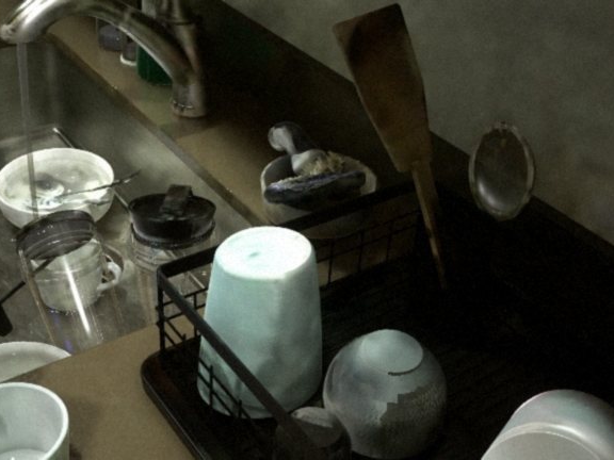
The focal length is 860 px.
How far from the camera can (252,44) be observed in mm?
1151

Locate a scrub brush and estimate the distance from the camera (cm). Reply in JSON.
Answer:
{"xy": [301, 154], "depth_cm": 94.0}

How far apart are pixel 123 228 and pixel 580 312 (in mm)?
685

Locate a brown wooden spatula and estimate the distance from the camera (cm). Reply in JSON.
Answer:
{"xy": [368, 53], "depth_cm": 71.9}

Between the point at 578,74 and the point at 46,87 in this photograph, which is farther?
the point at 46,87

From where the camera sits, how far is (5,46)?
1.33m

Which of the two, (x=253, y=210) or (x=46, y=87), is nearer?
(x=253, y=210)

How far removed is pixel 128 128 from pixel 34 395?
649mm

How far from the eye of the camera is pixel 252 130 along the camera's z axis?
1.12m

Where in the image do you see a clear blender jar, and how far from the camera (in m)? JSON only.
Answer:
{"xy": [94, 312], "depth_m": 0.942}

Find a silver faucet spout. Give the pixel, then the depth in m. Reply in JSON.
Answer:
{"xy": [166, 48], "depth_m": 1.058}

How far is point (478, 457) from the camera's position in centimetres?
68.4

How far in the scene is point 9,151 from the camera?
4.554 feet

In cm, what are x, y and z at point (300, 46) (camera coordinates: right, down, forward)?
(-0.9, -23.5, 109.5)

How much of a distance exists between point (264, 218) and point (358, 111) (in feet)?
0.56

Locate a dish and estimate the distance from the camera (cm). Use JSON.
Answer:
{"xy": [375, 405], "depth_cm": 63.8}

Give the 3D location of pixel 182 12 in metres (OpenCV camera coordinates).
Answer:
(-0.151, -0.264, 1.036)

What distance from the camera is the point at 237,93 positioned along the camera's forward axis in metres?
1.20

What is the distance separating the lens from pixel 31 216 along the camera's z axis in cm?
115.8

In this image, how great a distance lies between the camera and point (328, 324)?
0.78 metres

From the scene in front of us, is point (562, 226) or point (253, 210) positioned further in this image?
point (253, 210)

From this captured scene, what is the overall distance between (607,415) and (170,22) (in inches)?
29.11
